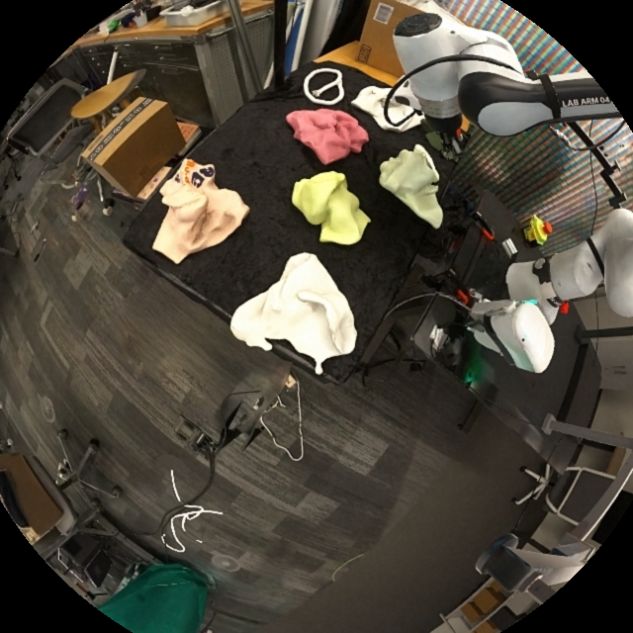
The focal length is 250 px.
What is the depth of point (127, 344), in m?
1.227
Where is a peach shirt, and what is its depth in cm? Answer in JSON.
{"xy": [191, 206], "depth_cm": 37.0}
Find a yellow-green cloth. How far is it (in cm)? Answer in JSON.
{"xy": [324, 208], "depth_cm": 42.6}
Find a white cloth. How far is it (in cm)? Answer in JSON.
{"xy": [325, 333], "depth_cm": 43.7}
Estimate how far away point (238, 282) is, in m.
0.468
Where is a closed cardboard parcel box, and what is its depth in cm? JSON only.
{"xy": [144, 150], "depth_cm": 64.2}
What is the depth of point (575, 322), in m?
0.654
